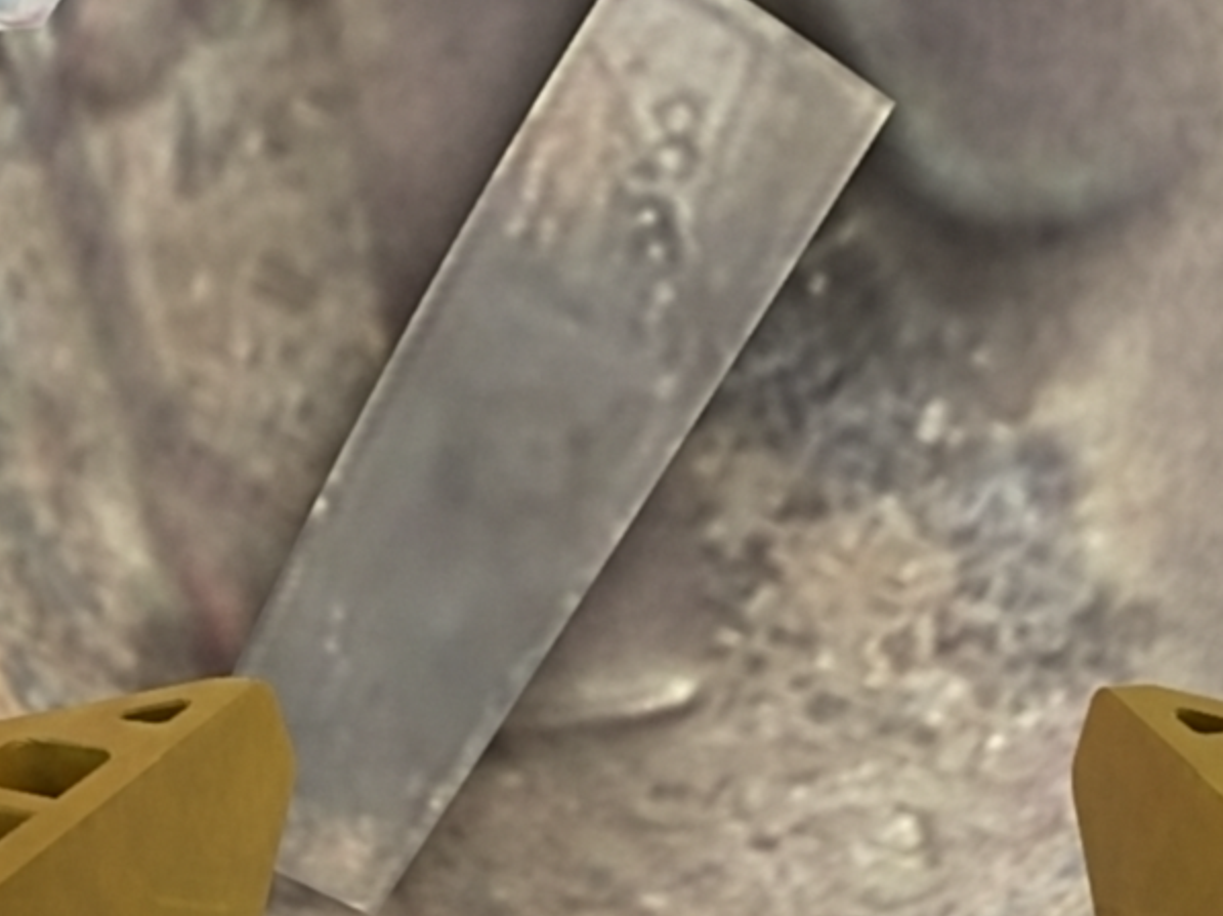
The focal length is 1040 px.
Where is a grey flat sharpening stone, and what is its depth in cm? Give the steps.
Position in the image: (525, 345)
Endpoints: (391, 359), (637, 512)
Apparent size = sqrt((637 - 391)^2 + (512 - 359)^2) = 290 px
True size ≈ 4.8 cm
Distance from the camera = focal length * true size / apparent size = 1040 * 4.8 / 290 = 17.2 cm
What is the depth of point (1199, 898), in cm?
6.7
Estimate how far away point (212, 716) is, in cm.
8.5
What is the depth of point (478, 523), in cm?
17.2
